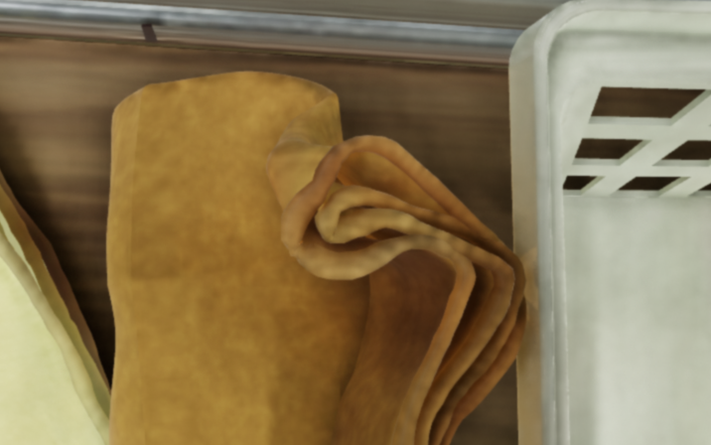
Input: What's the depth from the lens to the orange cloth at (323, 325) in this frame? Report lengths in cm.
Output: About 11.1 centimetres.
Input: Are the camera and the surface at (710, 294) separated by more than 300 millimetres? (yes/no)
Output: No.
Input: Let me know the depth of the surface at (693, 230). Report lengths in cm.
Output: About 15.2 centimetres.
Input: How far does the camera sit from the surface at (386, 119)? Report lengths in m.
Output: About 0.148 metres.
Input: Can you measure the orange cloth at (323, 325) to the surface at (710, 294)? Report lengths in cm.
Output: About 9.0 centimetres.
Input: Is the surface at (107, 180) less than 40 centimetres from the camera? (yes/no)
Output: Yes.
